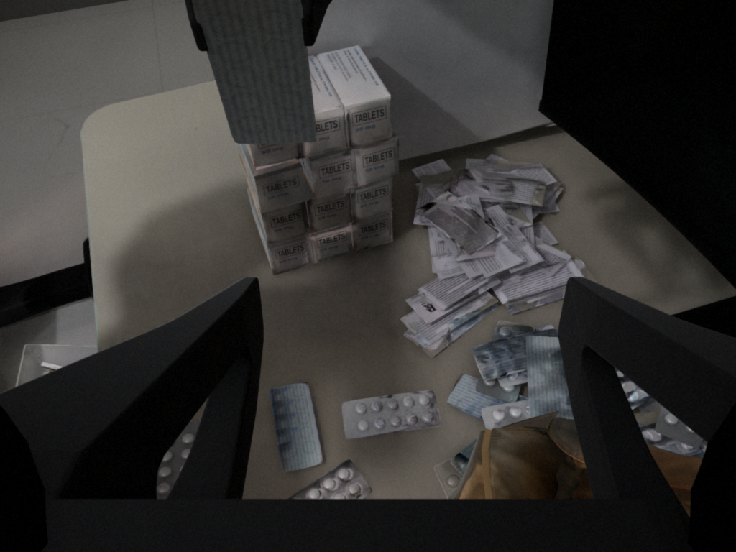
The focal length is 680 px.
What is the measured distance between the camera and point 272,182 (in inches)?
22.80

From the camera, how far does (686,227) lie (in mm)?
563

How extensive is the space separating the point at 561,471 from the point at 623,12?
1.483 feet

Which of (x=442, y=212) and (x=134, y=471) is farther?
(x=442, y=212)

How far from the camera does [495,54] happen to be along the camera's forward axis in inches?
26.98

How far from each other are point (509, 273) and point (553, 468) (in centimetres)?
44.6

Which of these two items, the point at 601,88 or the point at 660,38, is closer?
the point at 660,38

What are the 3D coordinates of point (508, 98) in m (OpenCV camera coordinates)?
(0.150, -0.189, 0.731)

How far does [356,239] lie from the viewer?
0.677 m

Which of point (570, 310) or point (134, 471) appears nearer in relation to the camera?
point (134, 471)

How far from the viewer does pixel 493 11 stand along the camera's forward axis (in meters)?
0.649

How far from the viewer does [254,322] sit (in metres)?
0.126

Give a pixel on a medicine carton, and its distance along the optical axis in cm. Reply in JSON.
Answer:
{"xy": [289, 189], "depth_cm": 59.3}

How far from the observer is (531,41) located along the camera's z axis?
68.6 centimetres

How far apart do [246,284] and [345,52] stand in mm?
531

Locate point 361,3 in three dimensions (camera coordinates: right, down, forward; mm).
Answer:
(-6, -242, 605)

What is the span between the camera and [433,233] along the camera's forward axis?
2.253 feet

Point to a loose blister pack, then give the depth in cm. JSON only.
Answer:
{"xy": [384, 416], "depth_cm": 56.4}

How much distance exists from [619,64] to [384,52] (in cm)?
21.2

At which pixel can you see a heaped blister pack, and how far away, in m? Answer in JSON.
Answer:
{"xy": [485, 354], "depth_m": 0.581}
